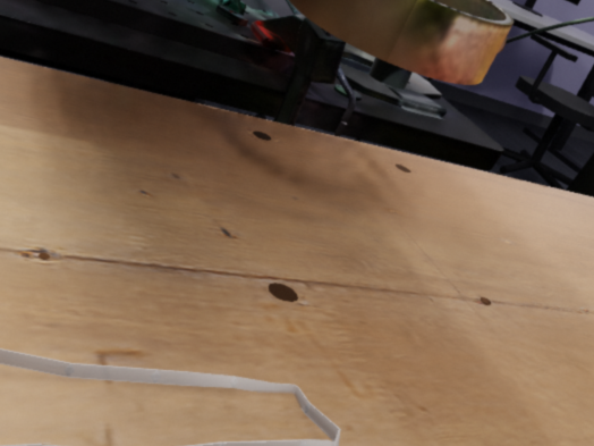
the tape roll at (439, 31) distance from lens: 0.263m
farther-by pixel (592, 235) vs pixel (163, 249): 0.185m
pixel (492, 398) vs pixel (53, 308) nearer: pixel (53, 308)
